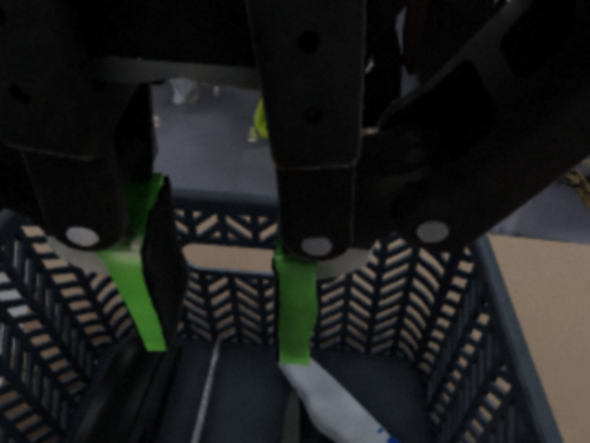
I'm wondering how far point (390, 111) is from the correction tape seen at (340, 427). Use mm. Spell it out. Two hundred millimetres
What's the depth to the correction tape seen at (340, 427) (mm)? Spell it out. Two hundred thirty-six millimetres
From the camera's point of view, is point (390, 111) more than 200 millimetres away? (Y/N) N
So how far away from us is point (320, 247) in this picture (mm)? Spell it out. Seventy-eight millimetres
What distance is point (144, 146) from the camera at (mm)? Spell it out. Ninety millimetres
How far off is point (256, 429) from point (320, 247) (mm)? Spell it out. Two hundred eleven millimetres
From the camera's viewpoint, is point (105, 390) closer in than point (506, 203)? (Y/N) N
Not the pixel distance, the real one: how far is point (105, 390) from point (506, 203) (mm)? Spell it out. Two hundred fifteen millimetres
